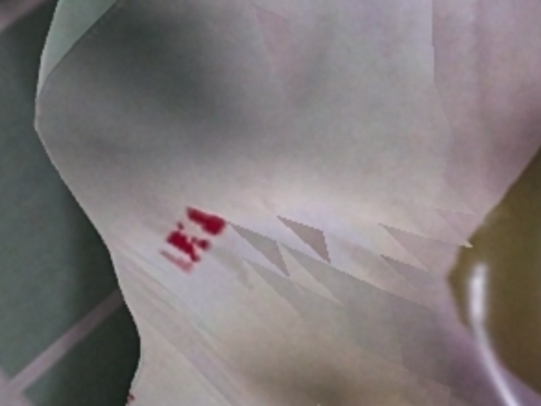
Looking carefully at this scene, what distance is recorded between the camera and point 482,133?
6.5 cm

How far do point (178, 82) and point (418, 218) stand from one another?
23 millimetres

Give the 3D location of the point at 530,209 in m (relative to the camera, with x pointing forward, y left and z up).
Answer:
(0.076, -0.022, -0.001)

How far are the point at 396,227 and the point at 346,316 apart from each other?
0.011 m

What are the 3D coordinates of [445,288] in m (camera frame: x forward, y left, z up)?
(0.080, -0.015, -0.007)

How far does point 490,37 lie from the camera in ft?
0.185

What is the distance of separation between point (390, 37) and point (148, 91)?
1.9cm

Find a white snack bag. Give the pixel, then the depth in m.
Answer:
[316,96], 0.062 m

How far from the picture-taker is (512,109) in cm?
6.3

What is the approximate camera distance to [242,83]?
0.203 feet

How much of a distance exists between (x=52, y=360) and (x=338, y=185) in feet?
0.261

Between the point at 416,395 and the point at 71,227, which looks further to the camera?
the point at 71,227

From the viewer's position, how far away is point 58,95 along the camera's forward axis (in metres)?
0.072

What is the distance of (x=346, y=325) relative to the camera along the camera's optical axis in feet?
0.274

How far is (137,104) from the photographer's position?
0.225 feet

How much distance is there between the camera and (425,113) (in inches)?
2.42
